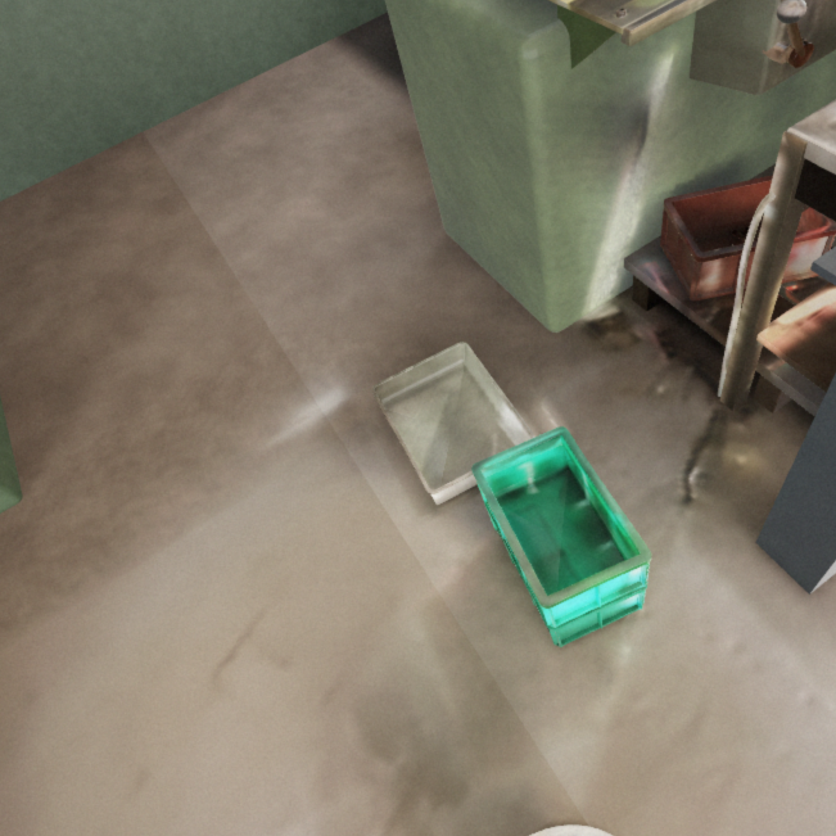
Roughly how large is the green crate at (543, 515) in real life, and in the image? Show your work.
Physical size ≈ 32.6 cm
Edge pixels: (523, 442), (606, 603)
Size in pixels = √((606 - 523)² + (603 - 442)²) = 181 px
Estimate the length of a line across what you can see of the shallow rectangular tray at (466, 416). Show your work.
Physical size ≈ 28.3 cm
Edge pixels: (403, 447), (502, 391)
Size in pixels = √((502 - 403)² + (447 - 391)²) = 114 px
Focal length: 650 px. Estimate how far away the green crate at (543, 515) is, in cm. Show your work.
Depth = focal length × physical size / size in pixels = 650 × 32.6 / 181 = 117.1 cm
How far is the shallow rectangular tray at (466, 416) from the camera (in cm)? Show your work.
Depth = focal length × physical size / size in pixels = 650 × 28.3 / 114 = 161.4 cm
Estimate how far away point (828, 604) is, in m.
1.250
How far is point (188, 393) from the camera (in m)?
1.849
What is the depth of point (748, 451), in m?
1.456
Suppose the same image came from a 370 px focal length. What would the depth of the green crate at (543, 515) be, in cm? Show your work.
Depth = focal length × physical size / size in pixels = 370 × 32.6 / 181 = 66.6 cm
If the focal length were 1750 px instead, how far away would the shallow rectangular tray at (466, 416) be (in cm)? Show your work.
Depth = focal length × physical size / size in pixels = 1750 × 28.3 / 114 = 434.4 cm
